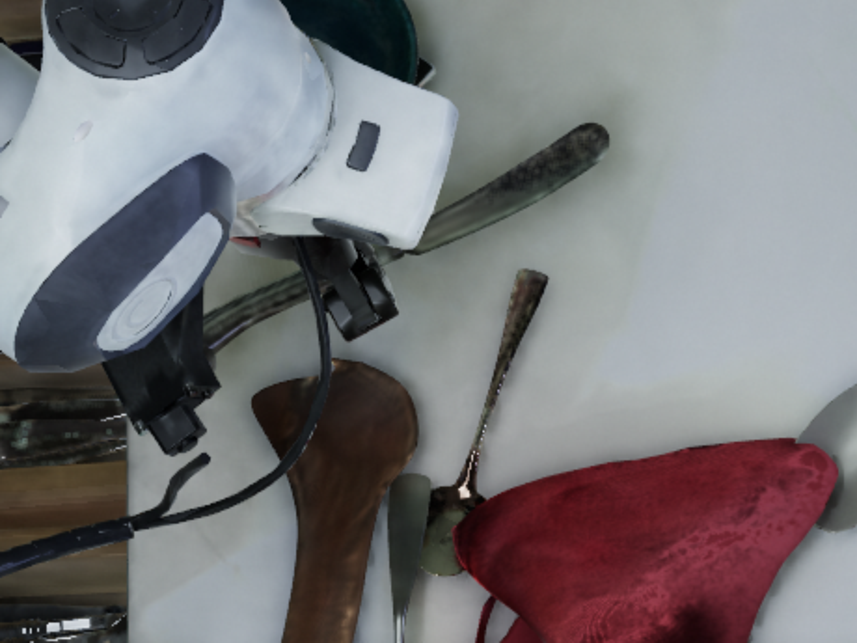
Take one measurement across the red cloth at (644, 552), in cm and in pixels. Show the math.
True size ≈ 15.5 cm
Opposite edges: (467, 572), (806, 534)
Apparent size = √((806 - 467)² + (572 - 534)²) = 341 px
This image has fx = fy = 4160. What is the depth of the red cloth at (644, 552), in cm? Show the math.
Distance from the camera = focal length · true size / apparent size = 4160 · 15.5 / 341 = 189.1 cm
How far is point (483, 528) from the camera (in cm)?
189.3
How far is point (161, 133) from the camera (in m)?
1.592
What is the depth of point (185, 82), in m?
1.577
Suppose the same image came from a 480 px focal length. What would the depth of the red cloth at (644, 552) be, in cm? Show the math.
Distance from the camera = focal length · true size / apparent size = 480 · 15.5 / 341 = 21.8 cm
